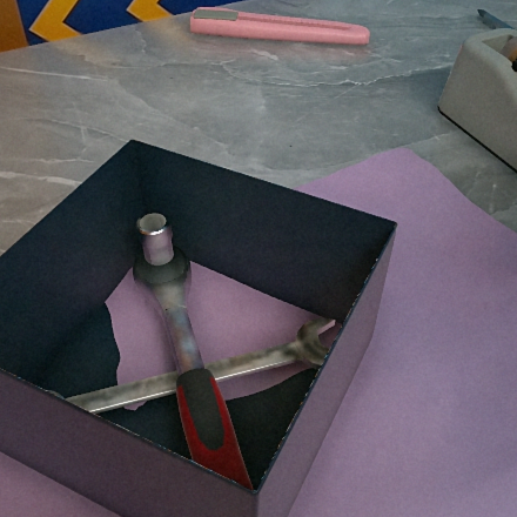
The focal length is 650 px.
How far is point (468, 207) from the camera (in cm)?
36.9
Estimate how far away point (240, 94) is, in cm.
46.0
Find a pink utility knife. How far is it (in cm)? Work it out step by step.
Pixel: (309, 27)
Endpoints: (190, 18), (369, 36)
Apparent size = sqrt((369 - 190)^2 + (36 - 18)^2) = 180 px
Physical size: about 14.3 cm
Distance from the camera = focal length * physical size / apparent size = 650 * 14.3 / 180 = 51.6 cm
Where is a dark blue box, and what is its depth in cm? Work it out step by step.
Pixel: (9, 366)
Endpoints: (3, 252), (337, 411)
Apparent size = sqrt((337 - 3)^2 + (411 - 252)^2) = 370 px
Physical size: about 14.0 cm
Distance from the camera = focal length * physical size / apparent size = 650 * 14.0 / 370 = 24.6 cm
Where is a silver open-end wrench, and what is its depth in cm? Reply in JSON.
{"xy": [266, 358], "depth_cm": 28.6}
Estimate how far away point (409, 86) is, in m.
0.470
